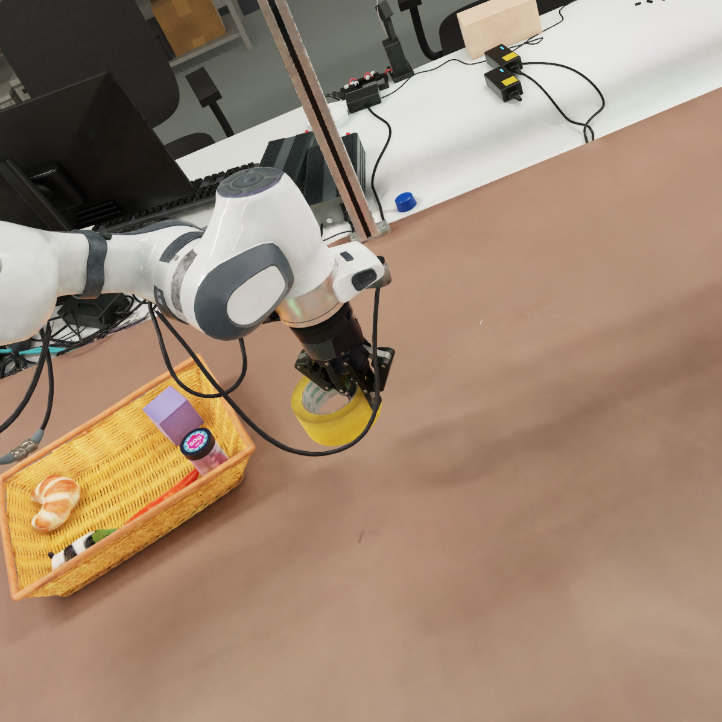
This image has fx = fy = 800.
How far away does the wood block at (x=506, y=20) sit from the point where this was shot?
(1) 5.74 meters
(2) 1.89 meters
(3) 3.29 meters
Answer: 2
Which would the camera see as farther away: the spot at (x=132, y=465) or the spot at (x=465, y=171)?
(1) the spot at (x=465, y=171)
(2) the spot at (x=132, y=465)
Answer: 1
I need to know which is nearer the camera, the spot at (x=566, y=442) or the purple block at (x=178, y=421).
(1) the purple block at (x=178, y=421)
(2) the spot at (x=566, y=442)
Answer: 2
